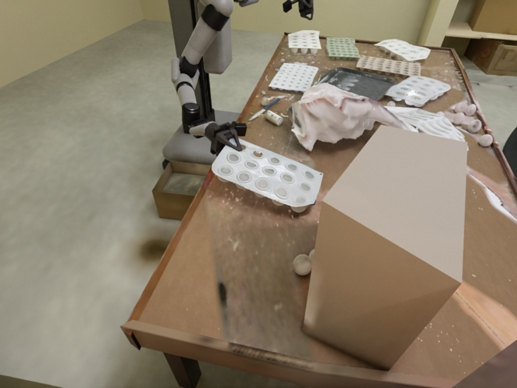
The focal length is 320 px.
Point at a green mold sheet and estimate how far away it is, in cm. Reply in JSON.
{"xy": [334, 46], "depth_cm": 185.3}
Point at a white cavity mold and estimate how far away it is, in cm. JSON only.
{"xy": [271, 171], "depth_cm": 93.0}
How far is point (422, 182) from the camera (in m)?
0.53
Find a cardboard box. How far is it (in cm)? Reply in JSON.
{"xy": [382, 281], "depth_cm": 46.8}
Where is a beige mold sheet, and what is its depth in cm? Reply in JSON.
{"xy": [399, 66], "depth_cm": 165.4}
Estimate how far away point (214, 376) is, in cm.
101.6
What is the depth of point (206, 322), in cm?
66.6
